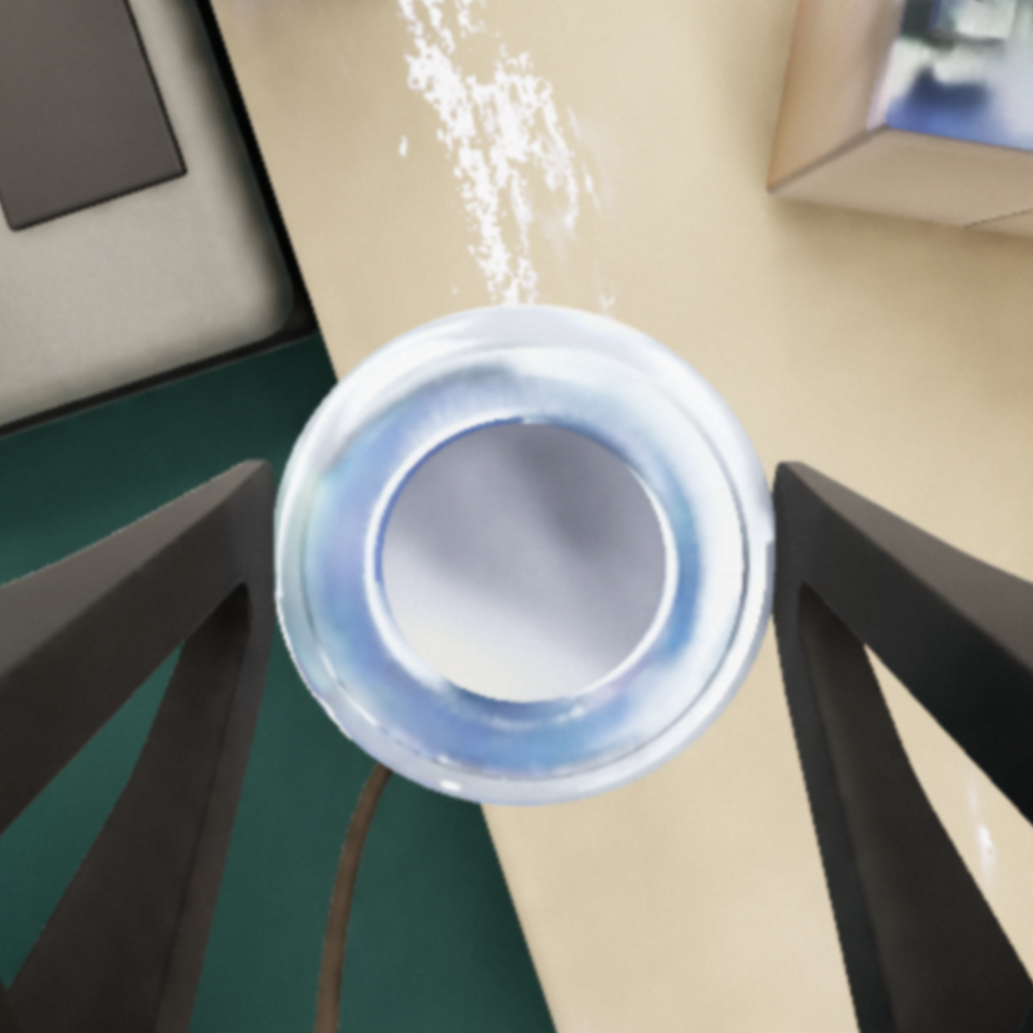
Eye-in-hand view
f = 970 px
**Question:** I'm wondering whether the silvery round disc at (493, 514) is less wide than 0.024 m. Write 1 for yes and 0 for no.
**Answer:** 0

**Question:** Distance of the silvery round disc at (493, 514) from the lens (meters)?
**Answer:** Looks like 0.11 m.

